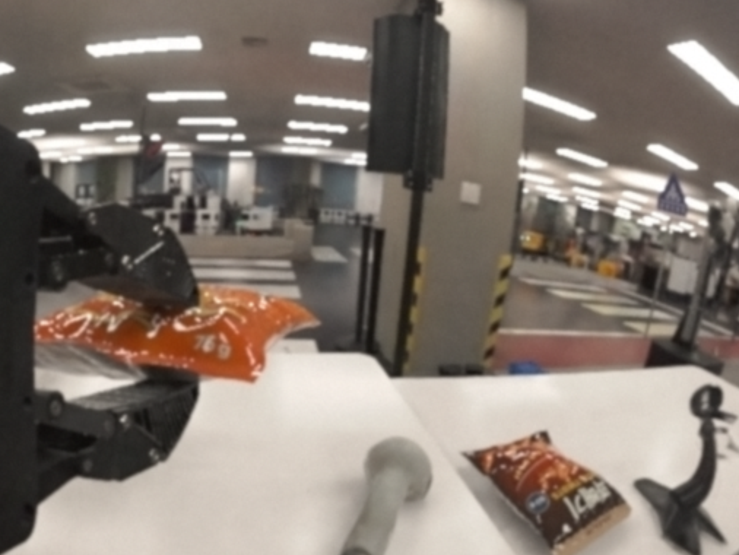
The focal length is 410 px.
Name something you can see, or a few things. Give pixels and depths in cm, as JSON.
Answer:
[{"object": "brown patterned snack bag", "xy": [549, 504], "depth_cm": 36.4}, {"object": "orange snack bag", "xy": [146, 336], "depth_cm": 15.2}, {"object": "black scanner stand", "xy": [684, 500], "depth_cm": 35.8}]

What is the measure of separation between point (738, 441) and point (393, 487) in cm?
82.9

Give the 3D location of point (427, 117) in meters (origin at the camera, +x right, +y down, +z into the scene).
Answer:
(0.230, -0.630, 1.509)

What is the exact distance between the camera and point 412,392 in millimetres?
722

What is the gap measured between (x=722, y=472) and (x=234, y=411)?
82.8 centimetres

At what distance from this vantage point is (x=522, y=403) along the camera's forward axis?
2.324ft

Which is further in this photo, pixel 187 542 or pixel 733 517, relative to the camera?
pixel 733 517

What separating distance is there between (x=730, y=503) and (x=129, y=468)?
75.9 centimetres

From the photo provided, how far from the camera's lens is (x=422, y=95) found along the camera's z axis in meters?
1.494

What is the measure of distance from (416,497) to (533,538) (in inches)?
6.33

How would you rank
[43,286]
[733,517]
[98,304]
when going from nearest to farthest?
[43,286], [98,304], [733,517]

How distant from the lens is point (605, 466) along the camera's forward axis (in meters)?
0.506

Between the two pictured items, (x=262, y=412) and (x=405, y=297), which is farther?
(x=405, y=297)

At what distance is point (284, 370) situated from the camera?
0.657 metres

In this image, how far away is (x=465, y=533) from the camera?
0.325 metres

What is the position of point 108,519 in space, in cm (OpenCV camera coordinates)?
(-24.0, 21.7, 27.1)

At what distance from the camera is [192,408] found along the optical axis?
6.52 inches

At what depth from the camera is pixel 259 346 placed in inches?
6.46
